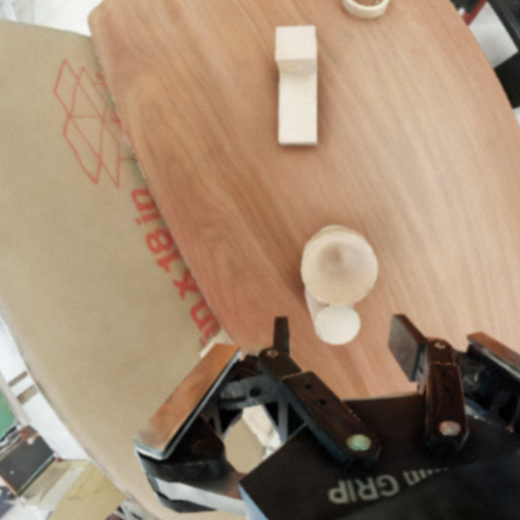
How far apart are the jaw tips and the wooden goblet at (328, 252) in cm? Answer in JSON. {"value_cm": 5.9}
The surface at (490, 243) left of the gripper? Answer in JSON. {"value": false}
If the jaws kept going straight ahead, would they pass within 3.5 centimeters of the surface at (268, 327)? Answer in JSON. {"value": false}
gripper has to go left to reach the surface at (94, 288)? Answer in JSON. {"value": true}
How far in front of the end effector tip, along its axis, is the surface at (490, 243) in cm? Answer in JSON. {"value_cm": 7.6}
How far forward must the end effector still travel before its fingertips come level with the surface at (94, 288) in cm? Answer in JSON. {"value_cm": 2.7}
